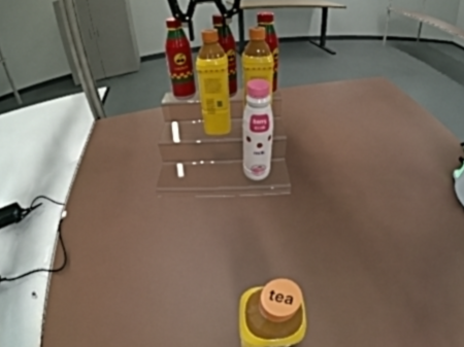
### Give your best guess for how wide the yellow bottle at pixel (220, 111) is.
0.059 metres

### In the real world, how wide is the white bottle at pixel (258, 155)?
0.053 metres

